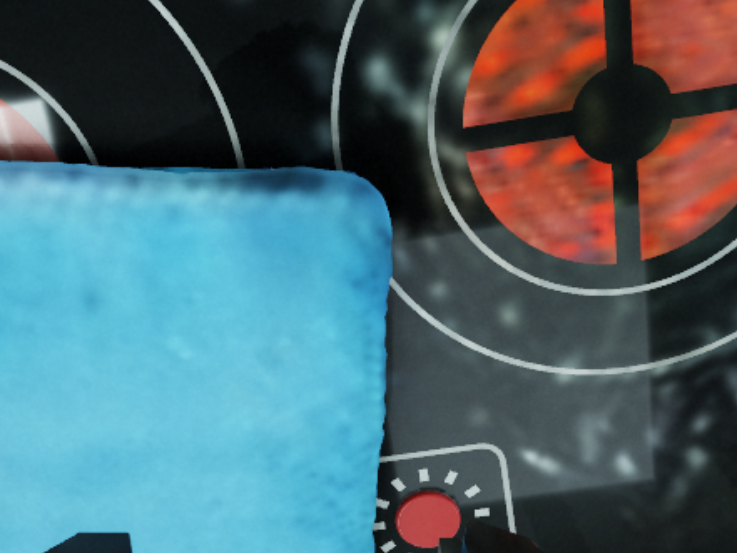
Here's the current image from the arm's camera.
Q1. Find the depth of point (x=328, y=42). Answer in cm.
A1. 15.3 cm.

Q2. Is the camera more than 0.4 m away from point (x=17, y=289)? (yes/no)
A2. No.

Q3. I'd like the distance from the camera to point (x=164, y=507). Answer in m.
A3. 0.174 m.

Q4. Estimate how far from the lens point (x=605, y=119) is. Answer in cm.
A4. 16.1 cm.

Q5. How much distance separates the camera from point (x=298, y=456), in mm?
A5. 172 mm.

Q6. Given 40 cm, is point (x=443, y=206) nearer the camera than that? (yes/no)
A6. Yes.

